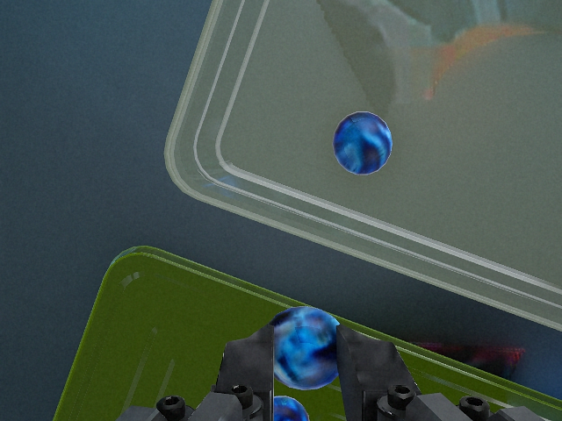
[request] To reach the blue ball at [350, 139], how far do I go left or right, up or down, forward or back?
a. 23 millimetres to the right, 68 millimetres down, 55 millimetres forward
b. 23 millimetres to the left, 68 millimetres down, 55 millimetres forward
c. 23 millimetres to the right, 68 millimetres up, 55 millimetres forward
d. 23 millimetres to the left, 68 millimetres up, 55 millimetres forward
[reply] c.
